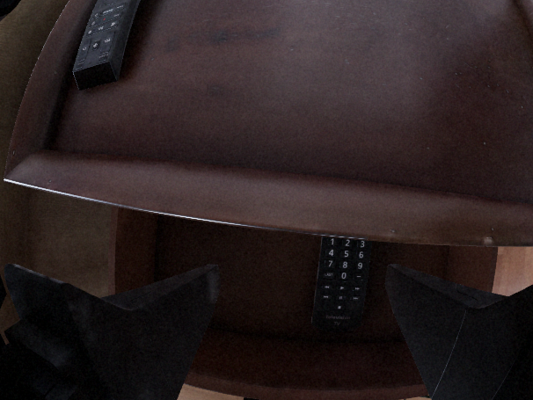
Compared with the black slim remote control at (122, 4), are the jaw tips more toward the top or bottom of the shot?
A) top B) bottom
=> B)
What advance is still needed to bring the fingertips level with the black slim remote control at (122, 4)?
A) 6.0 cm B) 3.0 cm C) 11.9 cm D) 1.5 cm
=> A)
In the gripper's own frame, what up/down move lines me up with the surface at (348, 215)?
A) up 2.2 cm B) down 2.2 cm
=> A)
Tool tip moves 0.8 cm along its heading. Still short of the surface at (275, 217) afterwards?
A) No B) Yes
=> B)
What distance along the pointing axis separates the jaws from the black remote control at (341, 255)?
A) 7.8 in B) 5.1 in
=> B)
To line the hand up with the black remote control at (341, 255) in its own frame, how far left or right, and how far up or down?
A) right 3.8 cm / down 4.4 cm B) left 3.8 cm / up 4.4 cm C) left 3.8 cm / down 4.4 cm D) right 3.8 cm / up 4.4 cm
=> A)
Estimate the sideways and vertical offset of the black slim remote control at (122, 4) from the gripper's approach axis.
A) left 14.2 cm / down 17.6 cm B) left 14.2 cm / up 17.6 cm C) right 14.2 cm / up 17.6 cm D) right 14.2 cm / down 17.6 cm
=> B)
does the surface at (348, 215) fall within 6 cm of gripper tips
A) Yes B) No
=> A)
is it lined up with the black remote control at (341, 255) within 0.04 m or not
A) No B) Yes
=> A)
